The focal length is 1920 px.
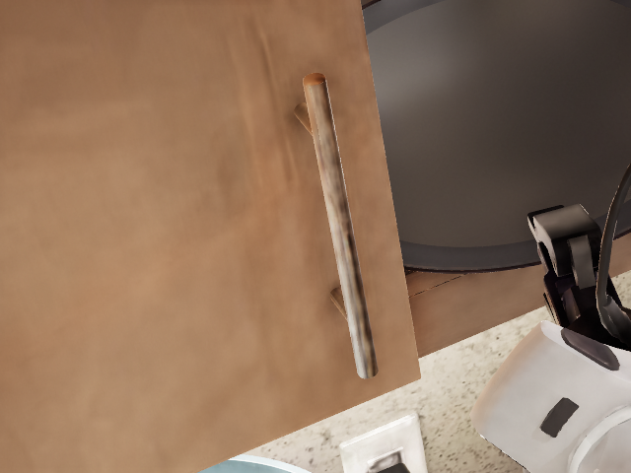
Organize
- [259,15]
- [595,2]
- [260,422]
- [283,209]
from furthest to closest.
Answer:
[595,2] > [260,422] > [283,209] > [259,15]

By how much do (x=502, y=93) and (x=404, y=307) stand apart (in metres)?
0.19

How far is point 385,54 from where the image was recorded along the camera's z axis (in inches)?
50.64

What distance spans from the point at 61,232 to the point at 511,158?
321 mm

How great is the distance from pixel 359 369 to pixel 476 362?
526 millimetres

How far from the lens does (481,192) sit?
1.16 metres

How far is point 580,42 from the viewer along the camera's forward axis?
1.25m

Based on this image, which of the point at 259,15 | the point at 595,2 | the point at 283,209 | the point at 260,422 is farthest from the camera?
the point at 595,2

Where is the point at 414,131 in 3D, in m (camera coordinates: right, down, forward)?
(0.063, -0.067, 1.220)

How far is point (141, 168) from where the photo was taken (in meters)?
0.99

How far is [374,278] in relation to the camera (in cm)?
109.4

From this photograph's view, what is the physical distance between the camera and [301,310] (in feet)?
3.56

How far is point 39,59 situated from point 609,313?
0.30 m

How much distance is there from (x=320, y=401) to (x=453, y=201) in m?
0.15

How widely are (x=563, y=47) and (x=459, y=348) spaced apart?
392 millimetres

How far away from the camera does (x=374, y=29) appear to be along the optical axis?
51.60 inches

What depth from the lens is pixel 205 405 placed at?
109.4 centimetres

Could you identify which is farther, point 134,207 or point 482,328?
point 482,328

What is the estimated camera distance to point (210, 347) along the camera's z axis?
3.518 feet

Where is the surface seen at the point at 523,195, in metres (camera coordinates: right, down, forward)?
(0.125, -0.025, 1.156)

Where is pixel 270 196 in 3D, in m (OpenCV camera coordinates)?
(-0.024, -0.022, 1.033)

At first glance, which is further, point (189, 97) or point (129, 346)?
point (129, 346)

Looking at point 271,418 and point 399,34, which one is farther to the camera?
point 399,34
